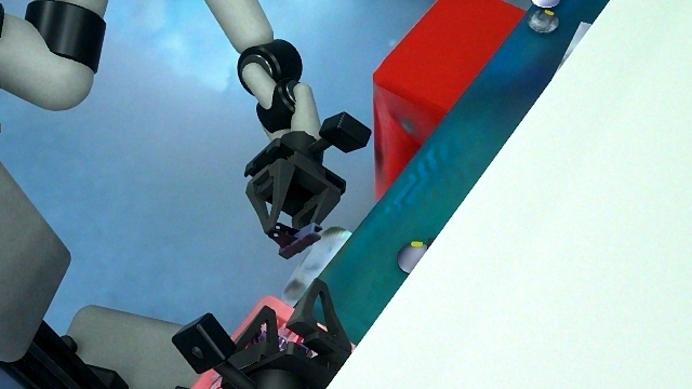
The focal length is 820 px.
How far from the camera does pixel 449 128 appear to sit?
1286 mm

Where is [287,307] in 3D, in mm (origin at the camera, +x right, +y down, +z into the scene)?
(-79, 152, 1105)

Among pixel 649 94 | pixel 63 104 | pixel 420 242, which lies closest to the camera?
pixel 649 94

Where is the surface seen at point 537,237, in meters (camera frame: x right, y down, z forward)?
(0.121, 0.027, 0.518)

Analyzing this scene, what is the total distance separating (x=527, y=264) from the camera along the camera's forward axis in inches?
20.03

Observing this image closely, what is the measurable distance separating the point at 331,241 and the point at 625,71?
1.120m

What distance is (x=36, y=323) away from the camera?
105.4 centimetres

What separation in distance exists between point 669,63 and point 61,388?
116.5cm

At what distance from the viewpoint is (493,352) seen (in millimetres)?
480

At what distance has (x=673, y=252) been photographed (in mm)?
505

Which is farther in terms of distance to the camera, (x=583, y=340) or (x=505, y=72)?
(x=505, y=72)

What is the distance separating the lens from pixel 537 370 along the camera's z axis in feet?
1.548

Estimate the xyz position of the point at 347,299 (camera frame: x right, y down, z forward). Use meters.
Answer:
(0.002, 0.146, 1.141)

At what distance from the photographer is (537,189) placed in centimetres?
53.7

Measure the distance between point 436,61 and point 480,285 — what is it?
1172 millimetres

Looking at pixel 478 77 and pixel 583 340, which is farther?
pixel 478 77

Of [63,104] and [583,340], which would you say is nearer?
[583,340]

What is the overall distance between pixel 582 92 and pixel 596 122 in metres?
0.028

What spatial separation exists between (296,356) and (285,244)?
0.591 feet

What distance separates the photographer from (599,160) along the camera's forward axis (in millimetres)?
545

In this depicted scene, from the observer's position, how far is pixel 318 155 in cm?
94.6

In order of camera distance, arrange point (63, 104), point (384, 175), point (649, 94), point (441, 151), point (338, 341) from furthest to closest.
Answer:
point (384, 175) > point (441, 151) > point (63, 104) > point (338, 341) > point (649, 94)

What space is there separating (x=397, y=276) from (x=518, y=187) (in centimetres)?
62.8
